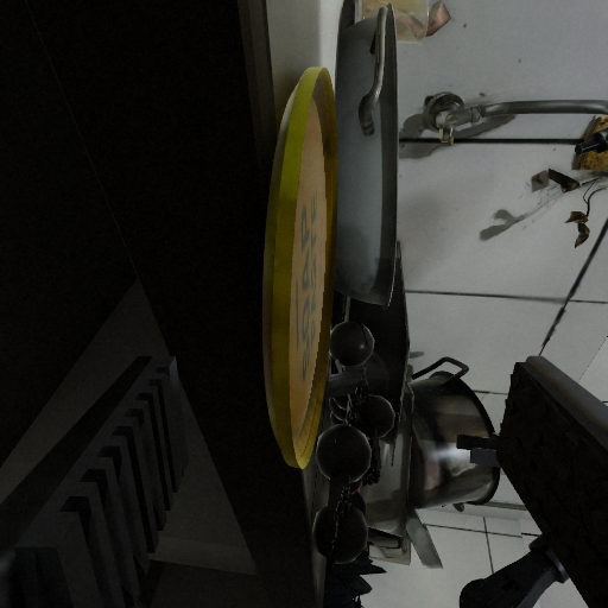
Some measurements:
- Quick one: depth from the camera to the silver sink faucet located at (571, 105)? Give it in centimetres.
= 54.3
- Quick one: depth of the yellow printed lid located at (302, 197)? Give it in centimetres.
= 11.0
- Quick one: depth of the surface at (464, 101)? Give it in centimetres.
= 62.1
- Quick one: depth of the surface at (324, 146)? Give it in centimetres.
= 16.5
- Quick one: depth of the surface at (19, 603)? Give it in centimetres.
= 3.9
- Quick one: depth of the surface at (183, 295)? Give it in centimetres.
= 11.7
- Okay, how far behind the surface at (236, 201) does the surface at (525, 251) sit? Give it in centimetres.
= 68.3
